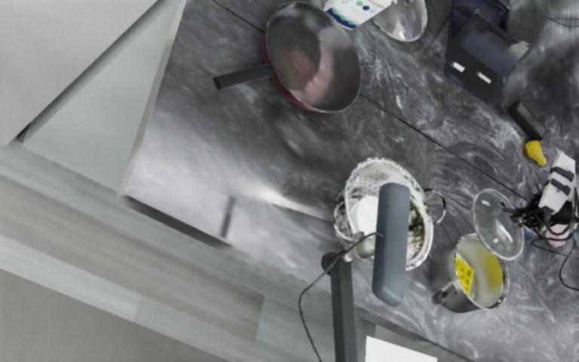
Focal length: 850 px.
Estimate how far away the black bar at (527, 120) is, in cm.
235.1
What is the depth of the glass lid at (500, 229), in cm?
199.1
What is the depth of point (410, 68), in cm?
213.4
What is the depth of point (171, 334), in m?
2.69
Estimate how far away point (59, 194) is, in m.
2.61
